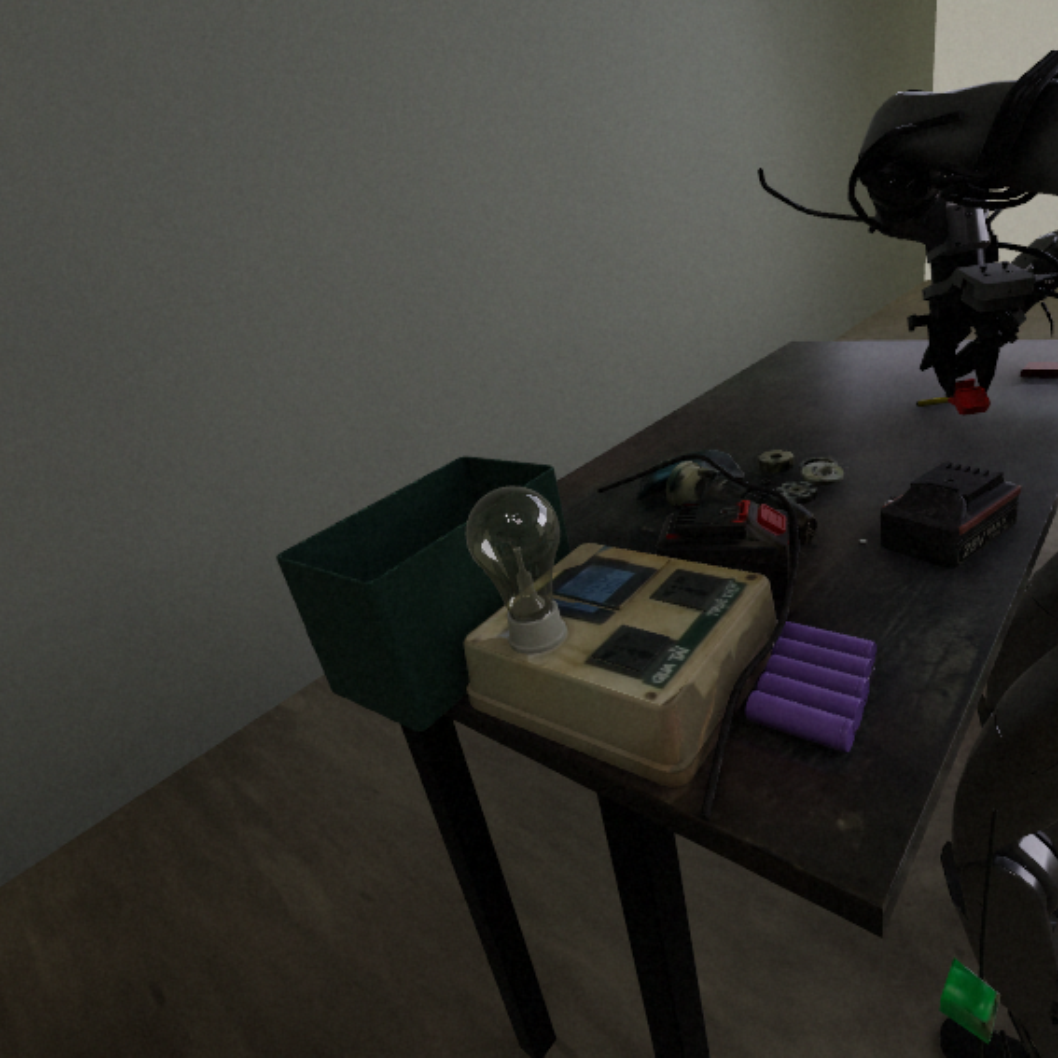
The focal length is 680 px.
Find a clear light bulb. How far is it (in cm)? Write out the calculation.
Location: (514, 515)
Edges: (472, 555), (555, 555)
Apparent size = 555 - 472 = 83 px
Physical size ≈ 5.1 cm
Depth = focal length × physical size / apparent size = 680 × 5.1 / 83 = 41.8 cm
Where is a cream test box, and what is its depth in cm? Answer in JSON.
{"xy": [626, 655], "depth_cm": 43.2}
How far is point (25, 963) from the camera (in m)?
1.231
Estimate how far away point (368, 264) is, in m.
1.809
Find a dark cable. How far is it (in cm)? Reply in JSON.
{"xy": [762, 655], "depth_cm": 45.7}
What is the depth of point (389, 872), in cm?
127.9
